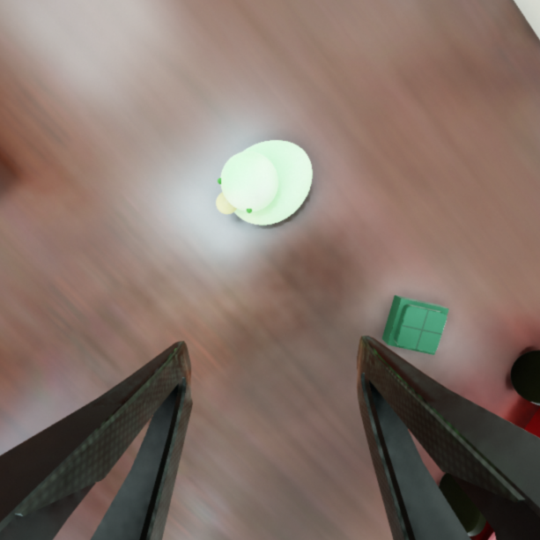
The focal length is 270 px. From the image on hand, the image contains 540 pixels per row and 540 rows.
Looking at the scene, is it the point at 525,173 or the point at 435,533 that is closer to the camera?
the point at 435,533

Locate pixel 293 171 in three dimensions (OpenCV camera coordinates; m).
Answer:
(0.013, -0.053, 0.143)

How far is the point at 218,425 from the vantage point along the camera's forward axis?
0.631 ft

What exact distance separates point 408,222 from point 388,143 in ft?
0.165

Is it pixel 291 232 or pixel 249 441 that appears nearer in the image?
pixel 291 232

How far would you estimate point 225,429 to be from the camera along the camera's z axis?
0.633ft

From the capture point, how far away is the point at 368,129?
0.162 meters

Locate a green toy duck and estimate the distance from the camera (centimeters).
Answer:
(251, 183), 12.1 centimeters

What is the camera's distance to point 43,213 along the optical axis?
0.172 m

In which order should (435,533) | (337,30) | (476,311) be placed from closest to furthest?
(435,533)
(337,30)
(476,311)

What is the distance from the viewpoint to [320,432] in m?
0.192

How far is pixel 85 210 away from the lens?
0.171 metres

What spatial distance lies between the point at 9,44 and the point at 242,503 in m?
0.334

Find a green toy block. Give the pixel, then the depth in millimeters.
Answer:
[418,324], 165 millimeters

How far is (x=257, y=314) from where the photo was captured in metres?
0.180

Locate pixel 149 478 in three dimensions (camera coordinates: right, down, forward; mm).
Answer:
(-32, 56, 73)

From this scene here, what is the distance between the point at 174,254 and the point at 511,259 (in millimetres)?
218

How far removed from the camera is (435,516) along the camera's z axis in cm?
6.6

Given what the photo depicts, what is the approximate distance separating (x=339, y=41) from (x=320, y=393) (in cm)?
22.1
